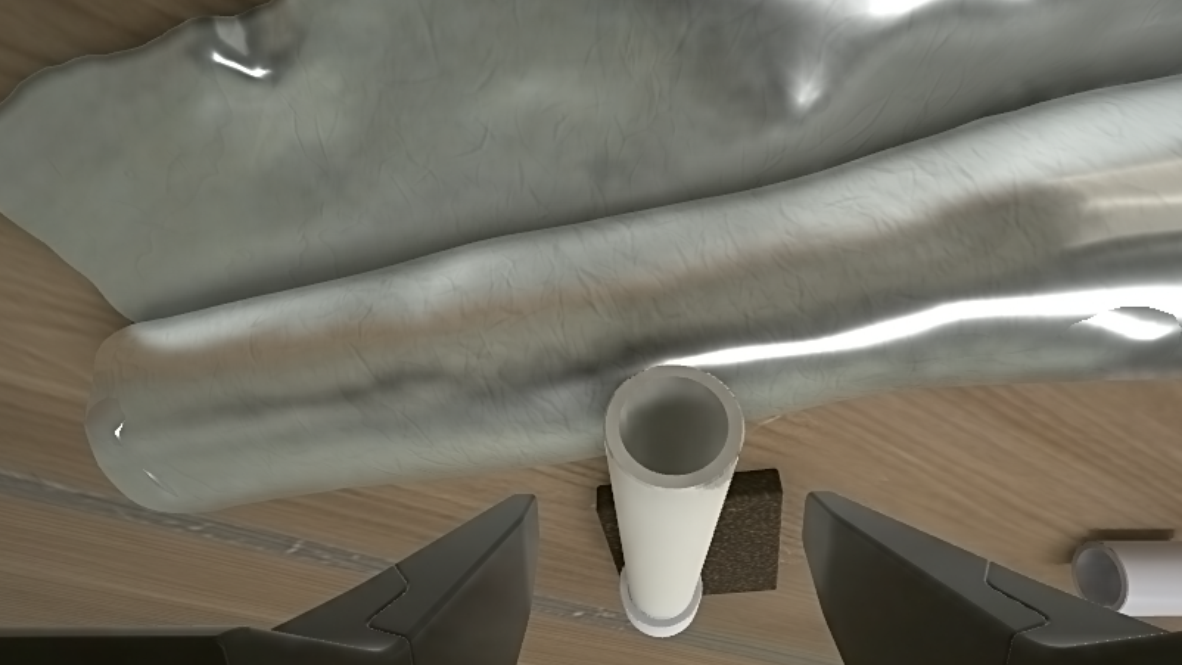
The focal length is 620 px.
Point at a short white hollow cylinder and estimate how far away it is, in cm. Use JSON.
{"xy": [1172, 574], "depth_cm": 27.0}
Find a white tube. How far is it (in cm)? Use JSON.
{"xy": [666, 500], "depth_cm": 11.4}
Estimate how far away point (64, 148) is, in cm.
14.3
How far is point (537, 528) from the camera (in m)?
0.109
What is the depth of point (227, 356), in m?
0.155
